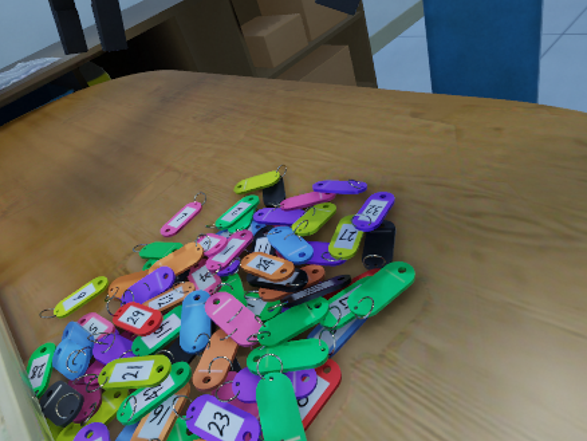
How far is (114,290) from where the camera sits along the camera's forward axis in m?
0.36

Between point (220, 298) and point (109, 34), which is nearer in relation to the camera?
point (220, 298)

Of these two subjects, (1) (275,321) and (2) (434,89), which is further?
(2) (434,89)

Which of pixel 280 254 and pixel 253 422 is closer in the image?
pixel 253 422

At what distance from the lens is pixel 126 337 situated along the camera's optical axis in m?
0.31

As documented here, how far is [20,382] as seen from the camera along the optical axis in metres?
0.29

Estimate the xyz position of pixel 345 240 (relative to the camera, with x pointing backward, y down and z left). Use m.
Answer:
(-0.323, 0.015, -0.038)

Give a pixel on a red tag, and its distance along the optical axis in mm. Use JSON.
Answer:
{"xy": [306, 406], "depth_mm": 238}

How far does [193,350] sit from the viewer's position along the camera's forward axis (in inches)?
11.21

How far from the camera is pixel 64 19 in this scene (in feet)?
1.41

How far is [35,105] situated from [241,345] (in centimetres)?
114.7

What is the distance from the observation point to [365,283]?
0.28 metres

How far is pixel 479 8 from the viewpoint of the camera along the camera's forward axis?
56.4cm

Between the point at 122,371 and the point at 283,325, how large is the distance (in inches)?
4.28

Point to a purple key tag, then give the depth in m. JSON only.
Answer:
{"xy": [153, 279], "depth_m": 0.341}

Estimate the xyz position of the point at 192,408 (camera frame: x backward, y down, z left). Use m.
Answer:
(-0.251, 0.108, 0.059)

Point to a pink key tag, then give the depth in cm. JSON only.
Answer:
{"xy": [174, 224], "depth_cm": 40.9}

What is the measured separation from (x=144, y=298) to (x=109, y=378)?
0.07 metres

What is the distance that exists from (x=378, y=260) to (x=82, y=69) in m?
1.02

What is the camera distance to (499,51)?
0.59 meters
